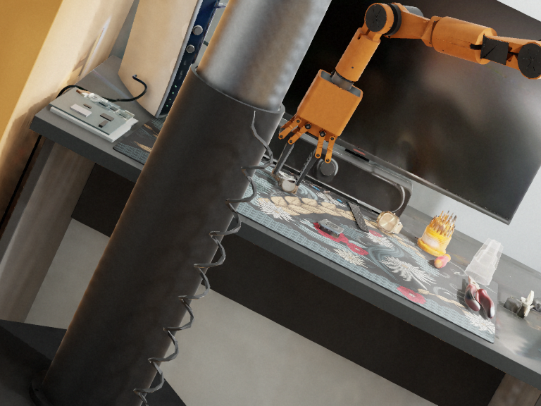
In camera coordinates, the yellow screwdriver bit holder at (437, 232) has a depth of 3.13 metres.
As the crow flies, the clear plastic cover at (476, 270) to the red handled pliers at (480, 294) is 0.12 metres.
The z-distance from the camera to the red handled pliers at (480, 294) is 2.99 metres.
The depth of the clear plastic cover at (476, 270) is 3.10 metres.
